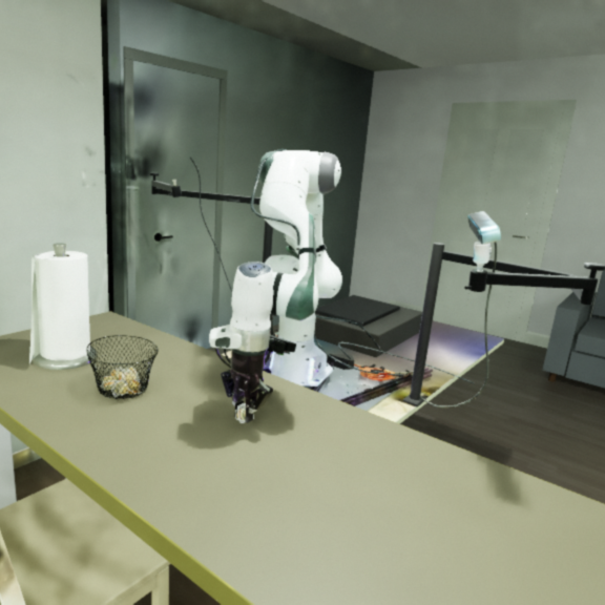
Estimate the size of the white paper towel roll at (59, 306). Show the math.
Actual size ≈ 29.3 cm
Edges: (59, 257), (59, 360)
Apparent size = 360 - 257 = 103 px
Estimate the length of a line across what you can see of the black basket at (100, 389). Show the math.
Actual size ≈ 15.9 cm
Edges: (92, 368), (151, 368)
Apparent size = 151 - 92 = 59 px
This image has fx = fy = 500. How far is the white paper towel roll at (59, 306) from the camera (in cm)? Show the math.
Depth = focal length × actual size / apparent size = 500 × 29.3 / 103 = 142.2 cm
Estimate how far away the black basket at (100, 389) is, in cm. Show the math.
Depth = focal length × actual size / apparent size = 500 × 15.9 / 59 = 134.7 cm
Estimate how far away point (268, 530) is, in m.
0.837
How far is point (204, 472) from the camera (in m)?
0.984
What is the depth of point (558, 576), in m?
0.774
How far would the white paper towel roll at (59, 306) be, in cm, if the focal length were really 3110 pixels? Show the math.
Depth = focal length × actual size / apparent size = 3110 × 29.3 / 103 = 884.7 cm
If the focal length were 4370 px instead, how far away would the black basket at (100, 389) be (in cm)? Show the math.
Depth = focal length × actual size / apparent size = 4370 × 15.9 / 59 = 1177.7 cm
